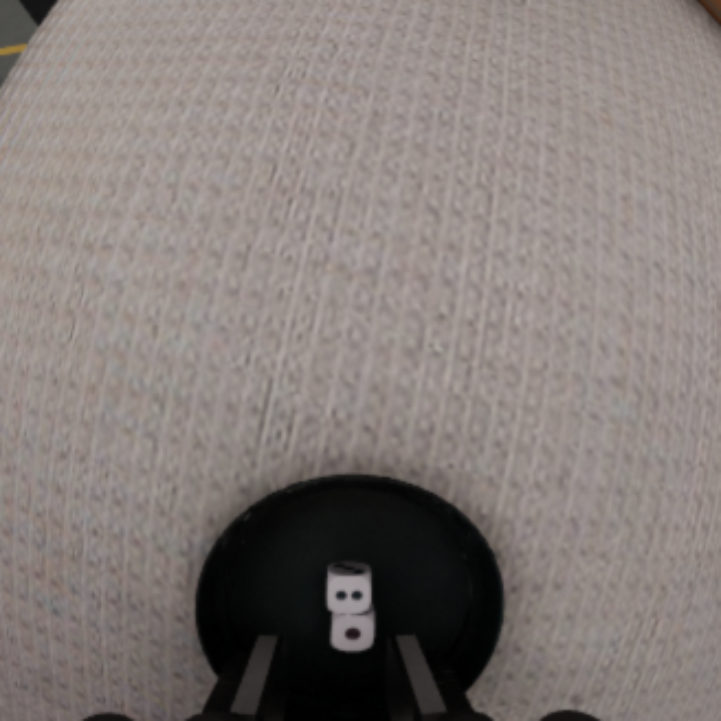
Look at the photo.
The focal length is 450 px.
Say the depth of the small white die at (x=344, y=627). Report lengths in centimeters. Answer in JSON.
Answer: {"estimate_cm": 10.5}
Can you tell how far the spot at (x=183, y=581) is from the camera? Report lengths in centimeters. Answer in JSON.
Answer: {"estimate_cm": 11.9}
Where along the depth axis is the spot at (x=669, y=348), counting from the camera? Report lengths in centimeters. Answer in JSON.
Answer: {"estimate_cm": 13.5}
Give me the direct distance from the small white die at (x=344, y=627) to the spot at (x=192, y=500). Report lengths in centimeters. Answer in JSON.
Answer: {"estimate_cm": 5.6}
